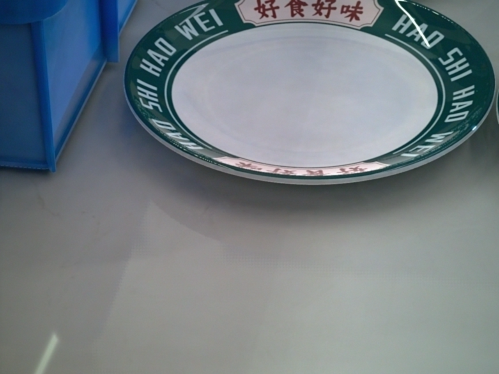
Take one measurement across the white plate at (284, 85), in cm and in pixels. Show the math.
Actual size ≈ 17.7 cm
Edges: (124, 92), (495, 92)
Size in the image = 495 - 124 = 371 px
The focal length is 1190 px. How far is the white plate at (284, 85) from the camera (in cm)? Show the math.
Distance = focal length * actual size / size in the image = 1190 * 17.7 / 371 = 56.8 cm
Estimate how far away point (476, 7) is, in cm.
67.4
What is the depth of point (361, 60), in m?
0.615
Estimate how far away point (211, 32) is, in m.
0.629
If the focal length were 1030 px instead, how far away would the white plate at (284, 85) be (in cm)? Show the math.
Distance = focal length * actual size / size in the image = 1030 * 17.7 / 371 = 49.1 cm
